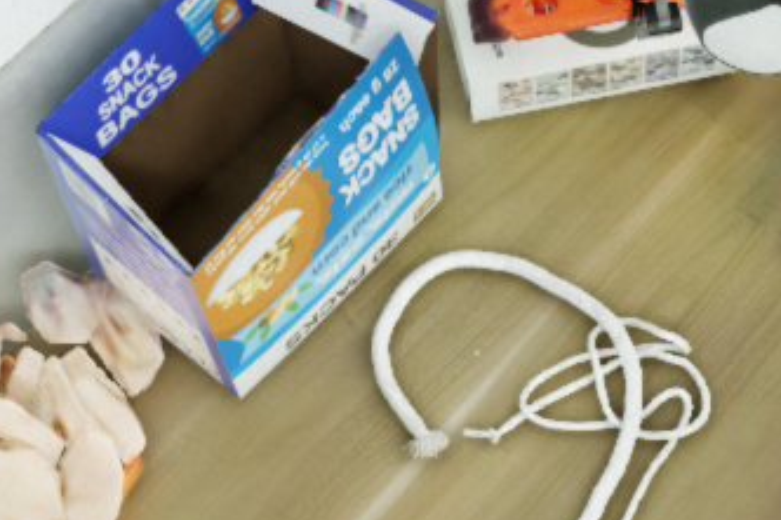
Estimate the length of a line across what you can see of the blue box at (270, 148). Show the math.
True size ≈ 26.5 cm
Opposite edges: (143, 21), (380, 258)
Apparent size = √((380 − 143)² + (258 − 21)²) = 335 px
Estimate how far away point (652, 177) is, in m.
1.622
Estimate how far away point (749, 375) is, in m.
1.552
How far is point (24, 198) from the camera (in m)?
1.517
